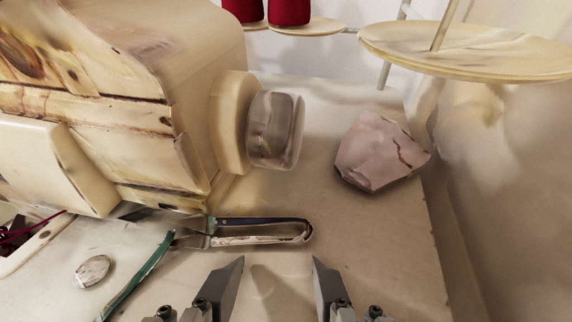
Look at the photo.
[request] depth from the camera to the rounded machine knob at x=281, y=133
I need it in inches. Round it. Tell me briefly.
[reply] Around 6 inches.
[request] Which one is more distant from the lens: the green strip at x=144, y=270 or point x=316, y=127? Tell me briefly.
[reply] I think point x=316, y=127.
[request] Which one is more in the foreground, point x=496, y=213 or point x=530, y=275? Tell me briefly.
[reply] Point x=530, y=275.
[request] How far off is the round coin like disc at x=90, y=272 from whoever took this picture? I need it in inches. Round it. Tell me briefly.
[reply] I'd estimate 6 inches.
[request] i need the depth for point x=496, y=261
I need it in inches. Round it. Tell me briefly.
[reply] Its depth is about 7 inches.
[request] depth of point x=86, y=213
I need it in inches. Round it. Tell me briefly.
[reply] Approximately 7 inches.
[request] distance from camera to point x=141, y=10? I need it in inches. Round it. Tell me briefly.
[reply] The depth is 5 inches.
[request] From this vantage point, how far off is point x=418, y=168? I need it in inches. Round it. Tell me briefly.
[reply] Looks like 9 inches.
